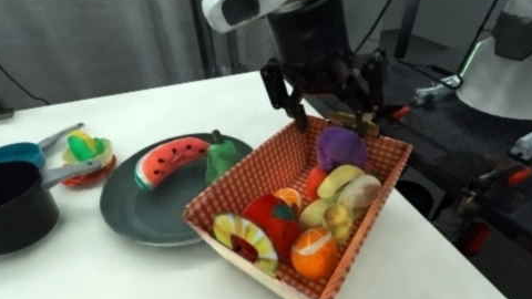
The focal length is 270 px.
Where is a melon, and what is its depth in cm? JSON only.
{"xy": [150, 164], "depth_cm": 41.0}
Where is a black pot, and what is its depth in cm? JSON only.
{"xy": [10, 192], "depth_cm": 41.5}
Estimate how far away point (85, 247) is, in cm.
37.8
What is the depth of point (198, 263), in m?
0.356
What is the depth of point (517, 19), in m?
0.394
